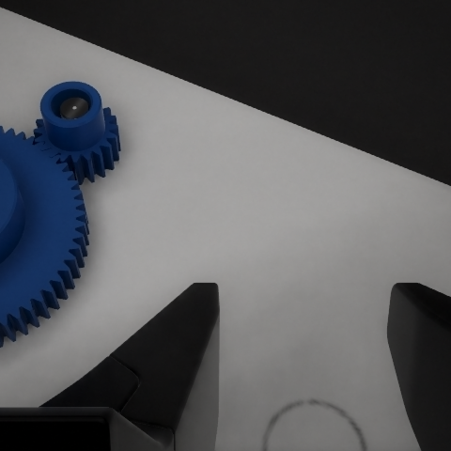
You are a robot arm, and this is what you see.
Tell me how much farther the gripper must advance to line up with the large blue toothed wheel at pixel 35,237.

2.1 inches.

Please estimate how far the small blue gear at pixel 83,141 lies ahead of the gripper tips along its pointing axis.

2.9 inches.

What's the distance from my viewpoint to the point at 69,343?

6.5 inches.

I'm aiming for the large blue toothed wheel at pixel 35,237: left or right from here?

Left.

Compute the displacement from the fingertips to the point at 2,80 in the end-effector frame.

3.0 inches to the left, 0.8 inches up and 4.3 inches forward.

In the wrist image, what vertical offset does the point at 69,343 have from the end effector's pointing axis?

1.2 inches down.

hand lined up w/ the small blue gear at pixel 83,141 to within 0.8 inches? (yes/no)

No.

If you want to line up with the point at 69,343, is it a left or a right move?

Left.

